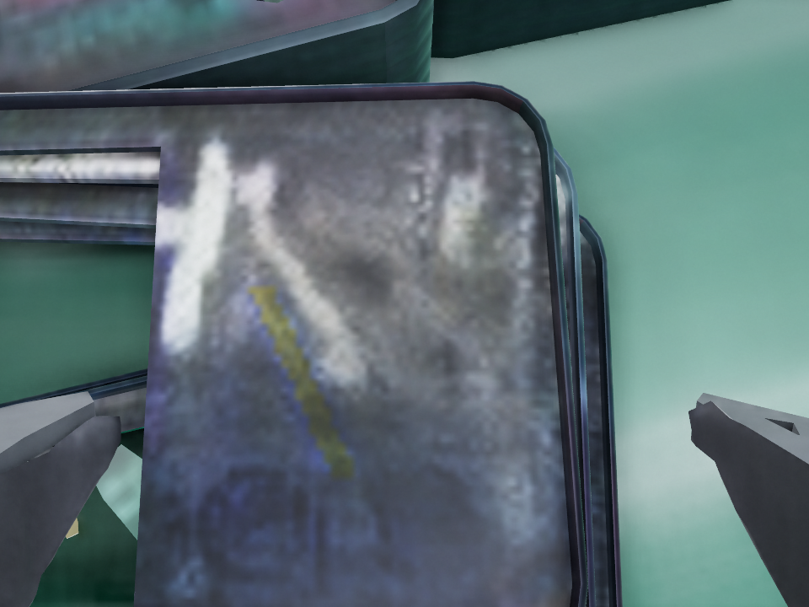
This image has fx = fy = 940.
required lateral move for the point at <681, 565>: Right.
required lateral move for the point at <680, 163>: Right.
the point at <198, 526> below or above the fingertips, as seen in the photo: Below.
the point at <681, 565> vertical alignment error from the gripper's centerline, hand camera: Down: 42 mm.
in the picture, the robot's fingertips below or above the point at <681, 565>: Above.
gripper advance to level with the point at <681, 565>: 29 mm.
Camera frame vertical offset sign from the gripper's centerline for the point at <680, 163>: Up.
